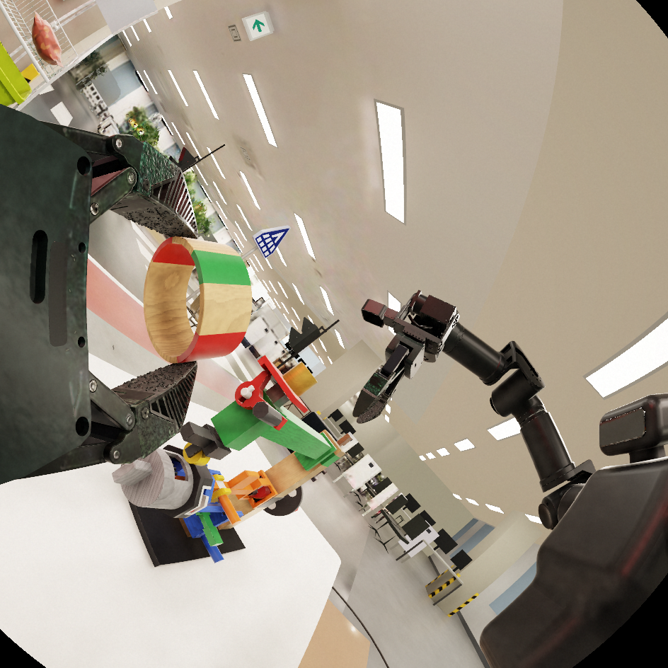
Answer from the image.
In camera coordinates, the red plate yellow knob at <280, 395> has a depth of 25.0 cm.
In the photo, the red plate yellow knob at <280, 395> is found to the right of the gripper.
In my own camera frame, to point at the red plate yellow knob at <280, 395> I have to go down.
